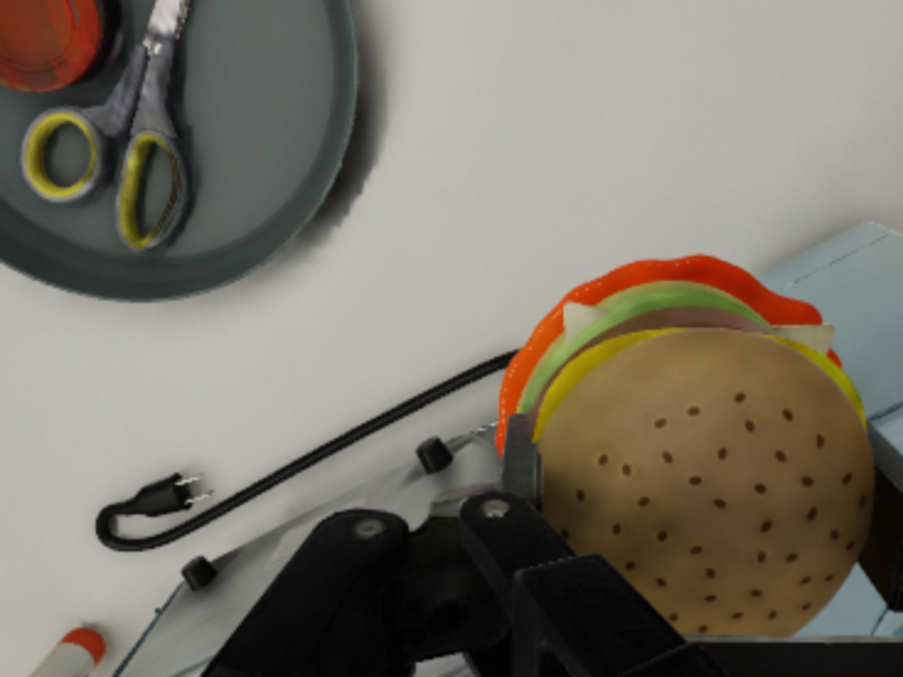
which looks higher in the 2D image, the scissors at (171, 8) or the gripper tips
The scissors at (171, 8).

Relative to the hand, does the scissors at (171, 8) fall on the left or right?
Left.

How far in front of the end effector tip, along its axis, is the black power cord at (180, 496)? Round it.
27 centimeters.

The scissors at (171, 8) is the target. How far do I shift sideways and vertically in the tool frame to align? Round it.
Left: 21 centimeters, up: 11 centimeters.

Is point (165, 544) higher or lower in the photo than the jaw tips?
Lower.

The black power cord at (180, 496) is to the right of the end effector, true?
No.

